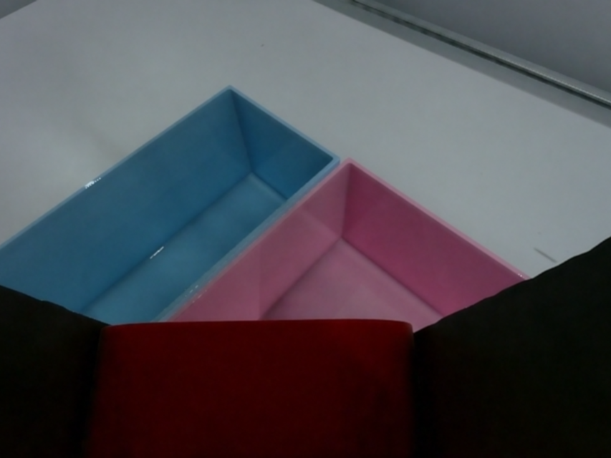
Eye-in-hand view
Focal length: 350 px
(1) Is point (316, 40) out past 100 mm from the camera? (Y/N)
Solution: Y
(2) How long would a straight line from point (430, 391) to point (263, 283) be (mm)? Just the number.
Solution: 106
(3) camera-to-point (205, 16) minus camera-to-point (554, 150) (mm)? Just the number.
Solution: 97
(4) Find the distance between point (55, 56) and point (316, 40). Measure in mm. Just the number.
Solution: 241
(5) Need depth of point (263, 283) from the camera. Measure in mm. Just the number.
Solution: 159
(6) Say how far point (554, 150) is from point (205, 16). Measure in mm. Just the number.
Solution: 319
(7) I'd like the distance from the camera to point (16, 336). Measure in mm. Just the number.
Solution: 45
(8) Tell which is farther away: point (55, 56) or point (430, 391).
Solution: point (55, 56)
